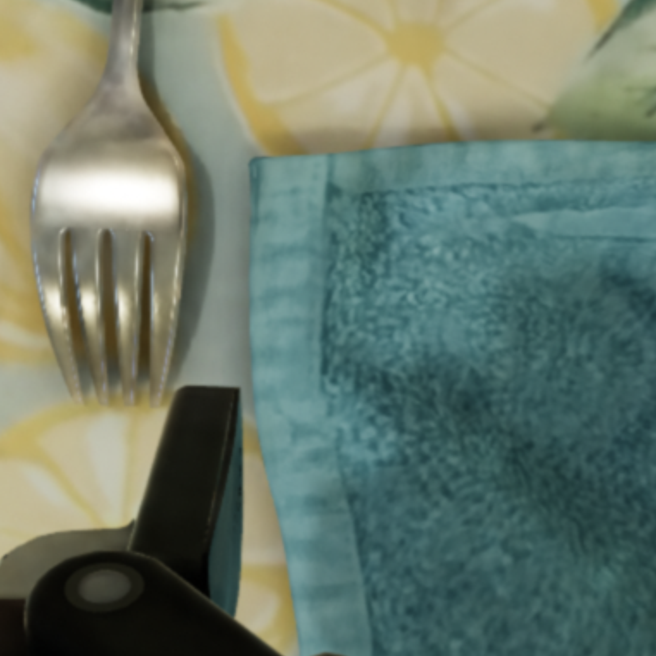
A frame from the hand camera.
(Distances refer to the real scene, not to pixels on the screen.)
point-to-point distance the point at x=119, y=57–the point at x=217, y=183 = 3.2 cm
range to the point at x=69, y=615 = 11.1 cm
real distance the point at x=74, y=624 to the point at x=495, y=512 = 18.1 cm
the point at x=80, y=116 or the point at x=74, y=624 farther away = The point at x=80, y=116
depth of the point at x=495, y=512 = 28.3 cm
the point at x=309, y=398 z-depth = 28.7 cm
